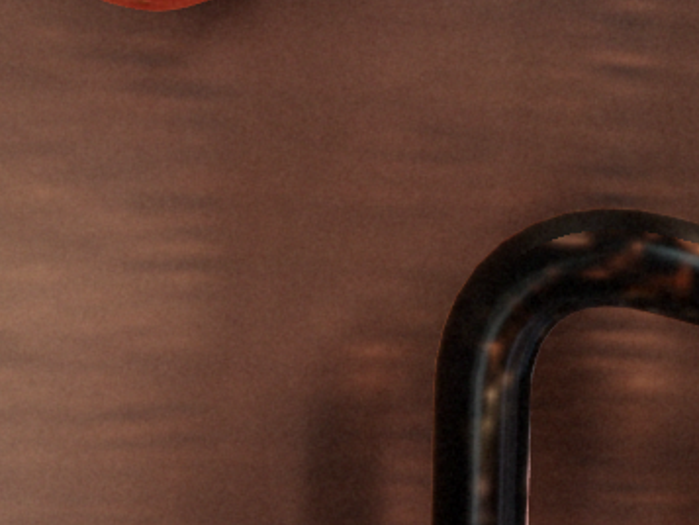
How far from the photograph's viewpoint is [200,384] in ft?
0.488

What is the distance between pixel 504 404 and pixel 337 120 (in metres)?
0.044

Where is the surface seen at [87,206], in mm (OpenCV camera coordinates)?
(-27, -6, 145)

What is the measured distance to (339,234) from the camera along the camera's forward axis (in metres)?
0.148

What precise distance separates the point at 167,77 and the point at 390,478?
0.160 feet

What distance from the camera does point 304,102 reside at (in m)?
0.146

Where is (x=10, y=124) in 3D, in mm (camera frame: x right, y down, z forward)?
(-34, -14, 143)

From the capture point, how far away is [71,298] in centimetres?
14.6

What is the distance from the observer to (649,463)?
0.156 m

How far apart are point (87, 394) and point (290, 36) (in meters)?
0.043

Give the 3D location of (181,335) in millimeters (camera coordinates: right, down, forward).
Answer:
(-18, 8, 148)

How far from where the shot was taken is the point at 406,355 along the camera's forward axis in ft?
0.495

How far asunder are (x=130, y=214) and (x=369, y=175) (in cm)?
2.5

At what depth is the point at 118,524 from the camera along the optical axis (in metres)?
0.149

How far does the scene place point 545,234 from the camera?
4.49 inches

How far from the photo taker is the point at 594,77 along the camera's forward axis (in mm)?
150
